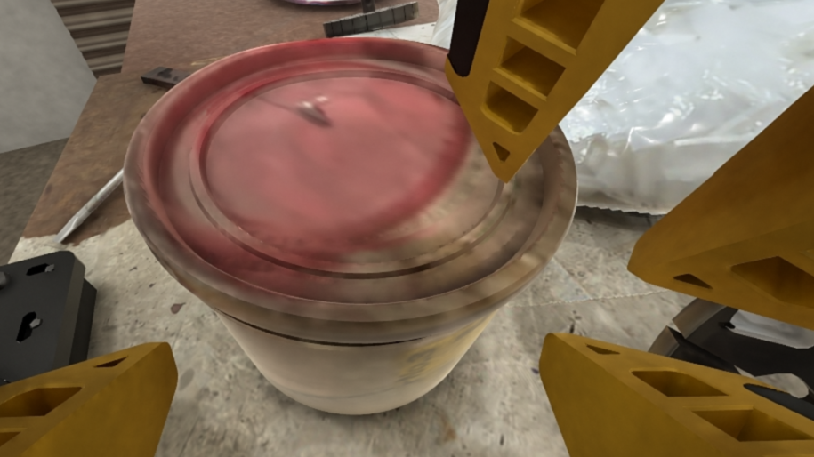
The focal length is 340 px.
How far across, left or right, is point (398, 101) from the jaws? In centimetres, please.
1.9 centimetres right
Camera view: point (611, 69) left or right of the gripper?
Right
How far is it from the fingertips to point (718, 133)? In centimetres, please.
Approximately 24.1 centimetres
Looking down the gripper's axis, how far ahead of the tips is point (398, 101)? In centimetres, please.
Approximately 9.1 centimetres
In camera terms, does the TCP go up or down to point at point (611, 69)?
Up
